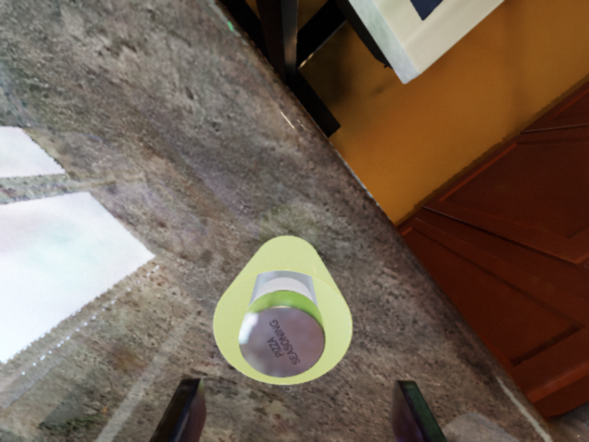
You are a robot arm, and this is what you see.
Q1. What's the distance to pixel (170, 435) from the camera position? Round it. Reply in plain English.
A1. Its depth is about 7 cm.

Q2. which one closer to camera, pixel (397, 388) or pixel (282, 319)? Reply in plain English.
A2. Pixel (397, 388), I think.

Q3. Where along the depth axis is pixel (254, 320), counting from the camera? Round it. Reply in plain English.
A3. Maybe 11 cm.

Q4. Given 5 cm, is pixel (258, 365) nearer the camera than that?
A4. No

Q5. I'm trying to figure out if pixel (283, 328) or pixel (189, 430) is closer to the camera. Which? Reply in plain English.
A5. Closer: pixel (189, 430)

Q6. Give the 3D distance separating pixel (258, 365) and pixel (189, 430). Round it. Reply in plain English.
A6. That's roughly 5 cm.

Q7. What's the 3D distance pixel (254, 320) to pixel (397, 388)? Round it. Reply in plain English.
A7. It comes to 6 cm.

